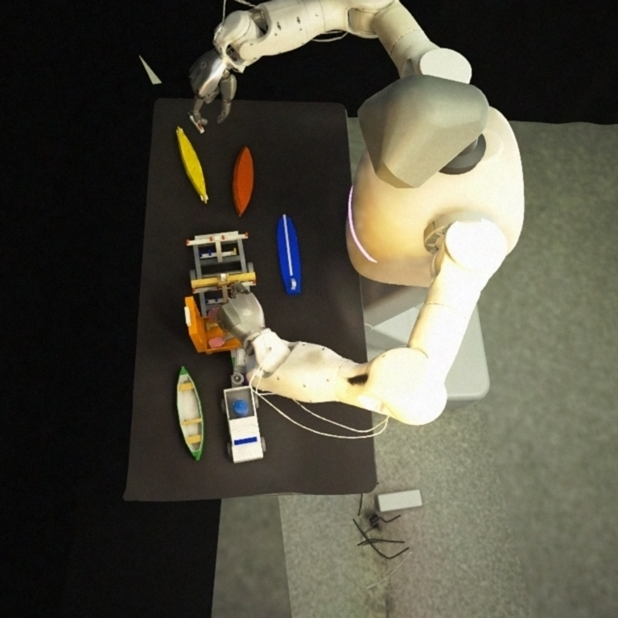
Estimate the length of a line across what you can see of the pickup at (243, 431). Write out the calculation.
Real size ~ 18.2 cm
Edges: (236, 385), (248, 461)
Size in the image = sqrt((248 - 236)**2 + (461 - 385)**2) = 77 px
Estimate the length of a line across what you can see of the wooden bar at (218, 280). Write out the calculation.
Real size ~ 15.0 cm
Edges: (191, 285), (254, 274)
Size in the image = sqrt((254 - 191)**2 + (285 - 274)**2) = 64 px
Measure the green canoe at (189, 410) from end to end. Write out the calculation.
Real size ~ 23.3 cm
Edges: (182, 366), (197, 460)
Size in the image = sqrt((197 - 182)**2 + (460 - 366)**2) = 95 px
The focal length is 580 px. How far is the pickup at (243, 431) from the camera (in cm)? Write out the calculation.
Depth = focal length * real size / size in the image = 580 * 18.2 / 77 = 137.1 cm
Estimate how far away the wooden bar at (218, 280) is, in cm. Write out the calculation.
Depth = focal length * real size / size in the image = 580 * 15.0 / 64 = 135.9 cm
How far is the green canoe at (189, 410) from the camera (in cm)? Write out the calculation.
Depth = focal length * real size / size in the image = 580 * 23.3 / 95 = 142.3 cm
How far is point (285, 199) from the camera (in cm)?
168.4
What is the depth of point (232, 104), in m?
1.80
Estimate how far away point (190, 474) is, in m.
1.38
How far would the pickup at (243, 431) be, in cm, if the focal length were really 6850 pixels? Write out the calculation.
Depth = focal length * real size / size in the image = 6850 * 18.2 / 77 = 1619.1 cm
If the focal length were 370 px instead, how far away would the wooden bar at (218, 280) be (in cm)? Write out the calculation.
Depth = focal length * real size / size in the image = 370 * 15.0 / 64 = 86.7 cm
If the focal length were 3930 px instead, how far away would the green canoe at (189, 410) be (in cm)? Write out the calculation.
Depth = focal length * real size / size in the image = 3930 * 23.3 / 95 = 963.9 cm
